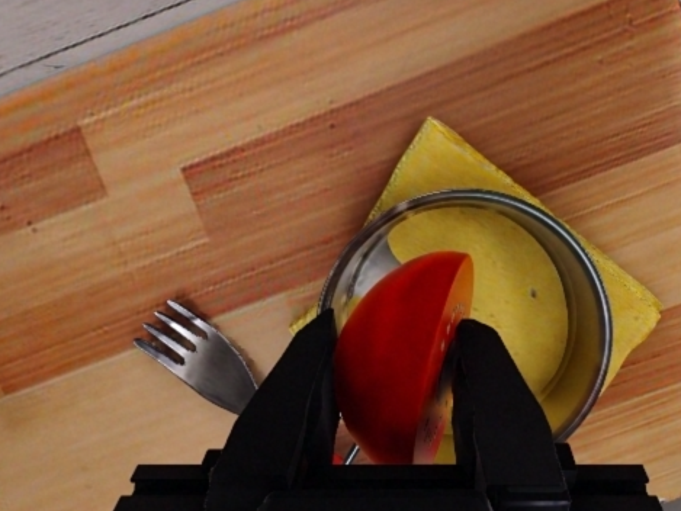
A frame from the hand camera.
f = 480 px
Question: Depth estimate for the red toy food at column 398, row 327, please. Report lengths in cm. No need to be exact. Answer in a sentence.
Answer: By my estimate, the red toy food at column 398, row 327 is 10 centimetres from the camera.

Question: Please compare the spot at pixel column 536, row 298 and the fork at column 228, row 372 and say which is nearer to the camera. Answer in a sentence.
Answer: Weighing the spot at pixel column 536, row 298 against the fork at column 228, row 372 for camera distance, the nearer is the spot at pixel column 536, row 298.

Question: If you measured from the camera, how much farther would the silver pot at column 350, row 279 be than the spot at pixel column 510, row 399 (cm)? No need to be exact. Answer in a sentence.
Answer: How much farther the silver pot at column 350, row 279 is than the spot at pixel column 510, row 399 from the camera: 9 centimetres.

